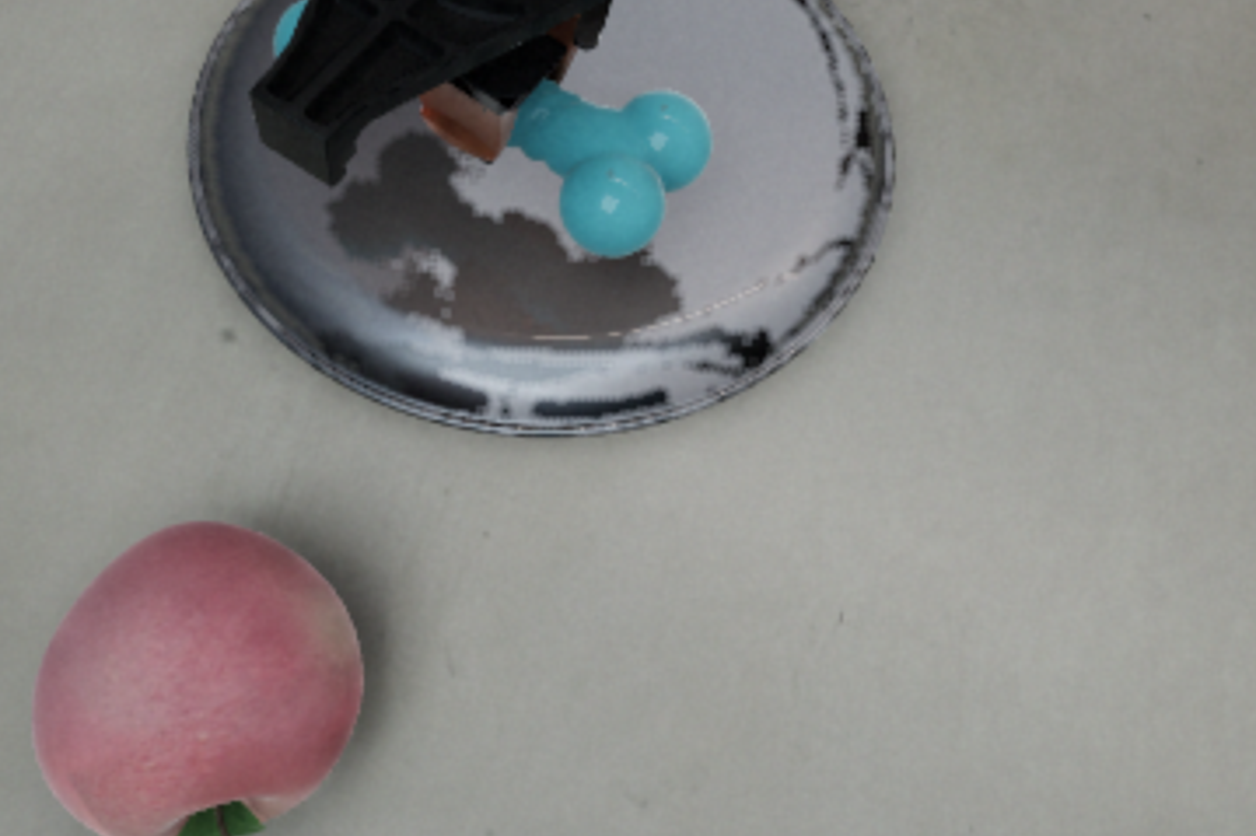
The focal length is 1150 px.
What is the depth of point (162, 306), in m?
0.38
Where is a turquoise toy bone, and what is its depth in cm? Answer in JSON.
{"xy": [551, 124], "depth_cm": 33.4}
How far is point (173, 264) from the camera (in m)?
0.39
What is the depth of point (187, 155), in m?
0.40
